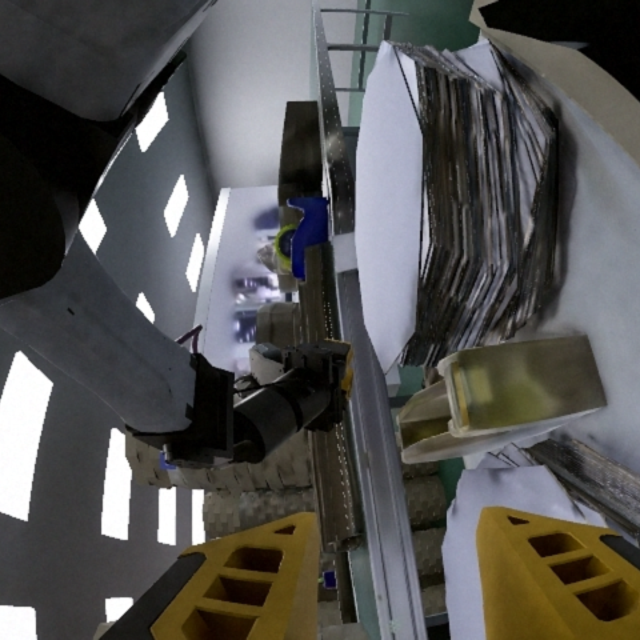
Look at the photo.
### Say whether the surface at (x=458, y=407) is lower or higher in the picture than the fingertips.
higher

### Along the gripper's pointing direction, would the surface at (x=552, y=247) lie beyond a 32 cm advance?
nope

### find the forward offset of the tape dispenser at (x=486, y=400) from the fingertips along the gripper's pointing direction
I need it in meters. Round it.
0.13 m

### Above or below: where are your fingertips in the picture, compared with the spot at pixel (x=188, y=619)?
above

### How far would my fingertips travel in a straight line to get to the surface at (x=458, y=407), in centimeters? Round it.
14 cm

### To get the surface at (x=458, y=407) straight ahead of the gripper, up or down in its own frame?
down

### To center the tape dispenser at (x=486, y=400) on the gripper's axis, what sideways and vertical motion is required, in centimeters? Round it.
7 cm right; 4 cm down

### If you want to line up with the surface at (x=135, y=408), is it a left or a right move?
left

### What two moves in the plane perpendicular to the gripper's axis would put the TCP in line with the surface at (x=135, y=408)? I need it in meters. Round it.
0.16 m left; 0.04 m down

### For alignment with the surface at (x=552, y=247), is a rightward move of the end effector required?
yep

